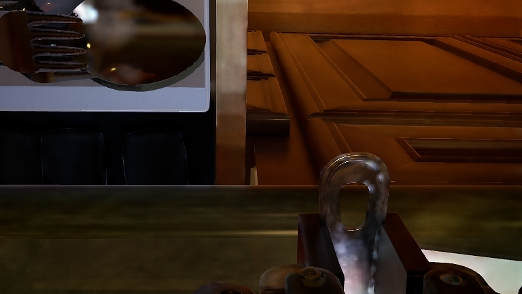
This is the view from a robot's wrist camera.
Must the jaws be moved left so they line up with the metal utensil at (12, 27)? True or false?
True
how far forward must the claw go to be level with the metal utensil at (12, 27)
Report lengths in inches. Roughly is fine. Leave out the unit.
8
